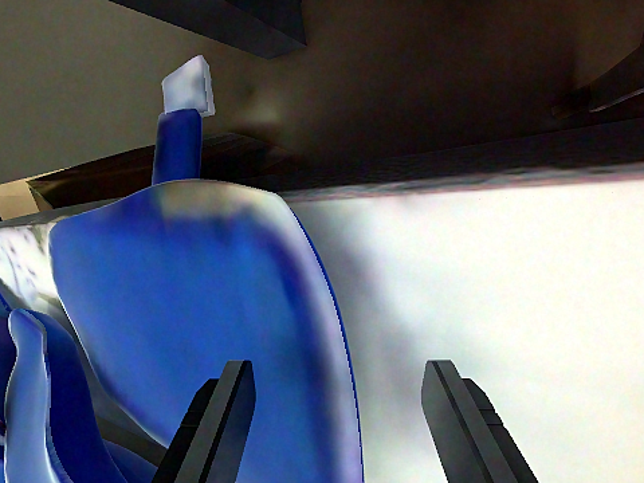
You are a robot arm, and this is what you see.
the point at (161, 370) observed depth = 0.146 m
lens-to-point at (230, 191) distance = 0.105 m
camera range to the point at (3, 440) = 0.226 m
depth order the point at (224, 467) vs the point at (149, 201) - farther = The point at (149, 201)
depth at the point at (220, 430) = 0.069 m
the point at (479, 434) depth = 0.067 m
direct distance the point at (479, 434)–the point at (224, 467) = 0.063 m
